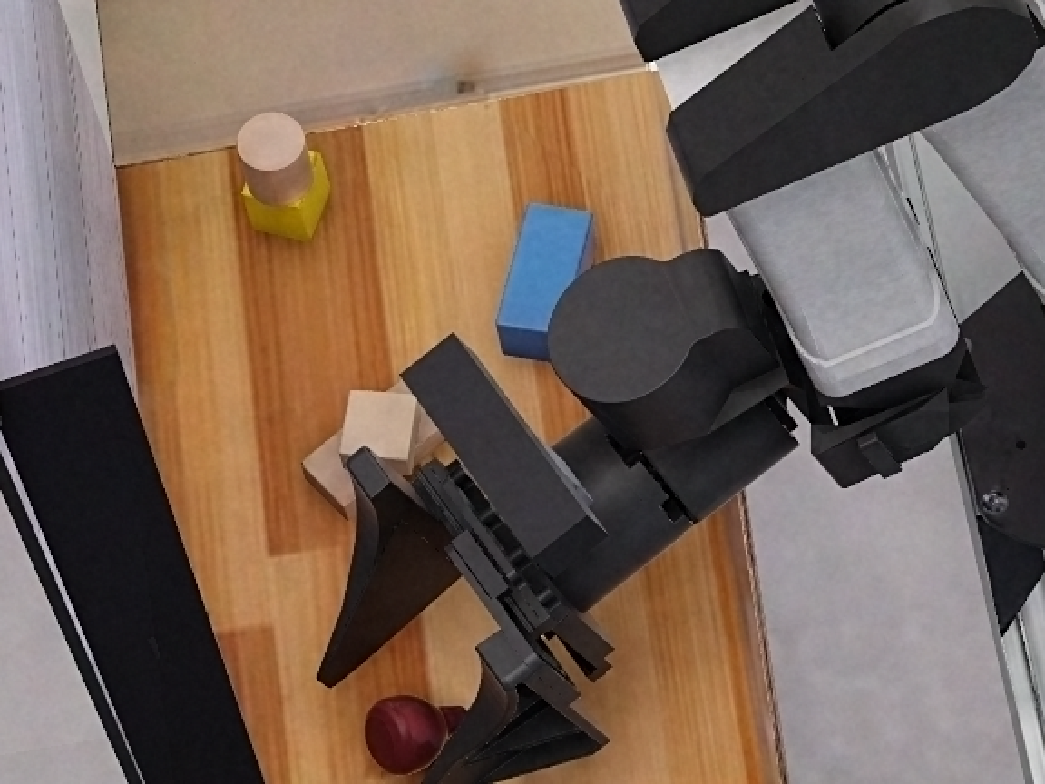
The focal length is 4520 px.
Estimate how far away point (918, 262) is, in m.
1.589
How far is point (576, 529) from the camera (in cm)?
159.4
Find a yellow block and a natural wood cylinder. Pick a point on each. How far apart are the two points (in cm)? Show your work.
Yellow block: pixel (287, 218), depth ≈ 188.4 cm
Natural wood cylinder: pixel (271, 155), depth ≈ 185.0 cm
Offset in the image plane ≈ 2.5 cm
Depth offset = 188.4 - 185.0 = 3.4 cm
Total distance = sqrt(offset in the image plane^2 + depth offset^2) = sqrt(2.5^2 + 3.4^2) = 4.2 cm
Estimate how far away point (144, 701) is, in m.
1.627
